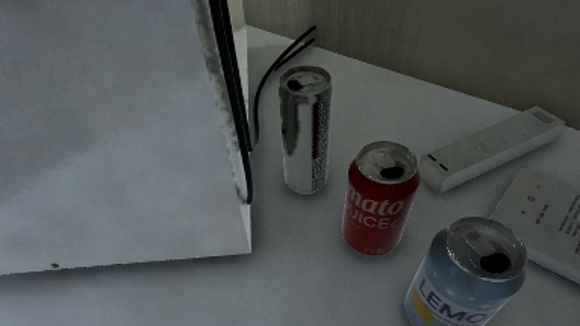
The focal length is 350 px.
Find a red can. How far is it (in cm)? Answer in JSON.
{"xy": [377, 181], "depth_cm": 31.2}
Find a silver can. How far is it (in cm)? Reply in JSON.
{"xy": [303, 126], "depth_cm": 37.9}
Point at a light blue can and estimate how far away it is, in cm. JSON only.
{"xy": [459, 272], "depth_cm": 25.4}
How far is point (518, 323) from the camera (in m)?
0.34
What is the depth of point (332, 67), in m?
0.67
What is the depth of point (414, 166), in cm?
32.3
